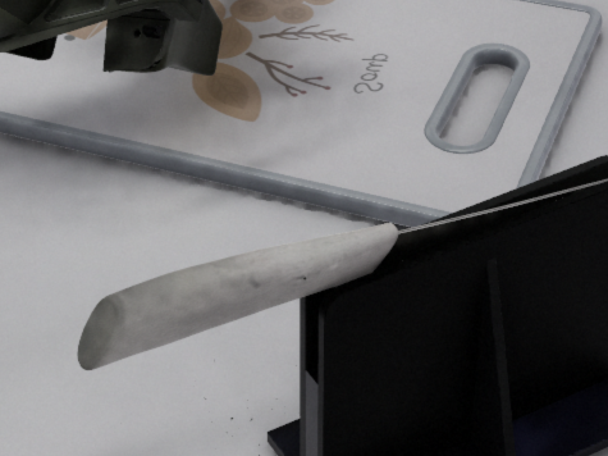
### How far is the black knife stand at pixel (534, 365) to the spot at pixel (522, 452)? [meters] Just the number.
0.039

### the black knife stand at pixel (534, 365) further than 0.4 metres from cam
yes

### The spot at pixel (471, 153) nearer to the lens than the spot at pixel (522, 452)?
no

